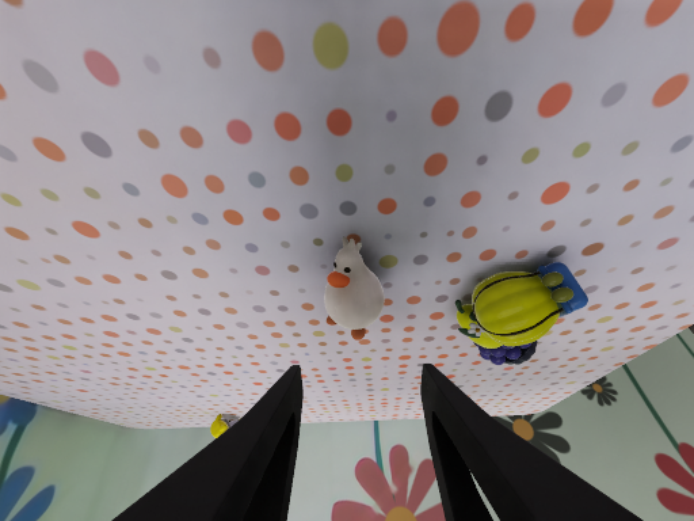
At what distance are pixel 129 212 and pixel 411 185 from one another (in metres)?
0.107

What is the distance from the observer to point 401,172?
0.101 m

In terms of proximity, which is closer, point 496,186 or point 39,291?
point 496,186

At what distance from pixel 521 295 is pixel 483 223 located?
3.7 cm

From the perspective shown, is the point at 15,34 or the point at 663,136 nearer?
the point at 15,34

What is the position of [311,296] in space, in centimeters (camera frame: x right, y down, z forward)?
(-2.0, 2.0, 16.3)

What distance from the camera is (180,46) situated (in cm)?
7.2

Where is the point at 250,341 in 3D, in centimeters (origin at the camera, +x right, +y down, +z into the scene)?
(-6.8, 5.7, 20.9)

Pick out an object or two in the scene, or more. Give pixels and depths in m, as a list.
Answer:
- yellow toy fruit (525,300): 0.127 m
- small white chick figurine (365,300): 0.124 m

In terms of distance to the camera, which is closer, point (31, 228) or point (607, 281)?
point (31, 228)

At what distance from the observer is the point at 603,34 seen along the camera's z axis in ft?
0.233

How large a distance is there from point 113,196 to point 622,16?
6.20 inches

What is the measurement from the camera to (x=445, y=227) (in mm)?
122

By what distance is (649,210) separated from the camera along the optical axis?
4.55 inches

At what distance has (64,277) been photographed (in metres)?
0.147

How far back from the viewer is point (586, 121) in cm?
8.8

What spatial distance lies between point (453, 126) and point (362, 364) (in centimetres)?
20.4

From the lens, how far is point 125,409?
0.363m
